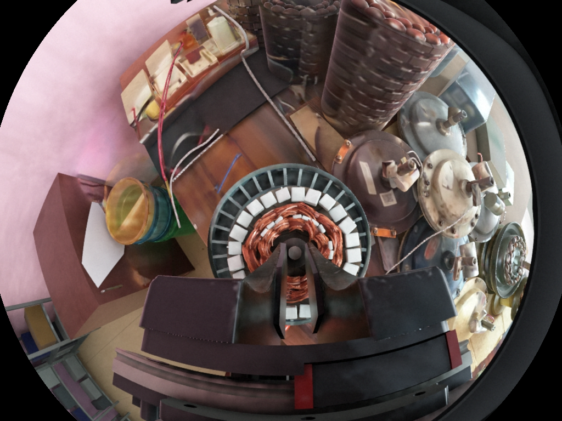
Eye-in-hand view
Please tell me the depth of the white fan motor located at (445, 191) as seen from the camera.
241 mm.
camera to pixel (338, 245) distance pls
152 mm.
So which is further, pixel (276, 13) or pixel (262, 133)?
Pixel (262, 133).
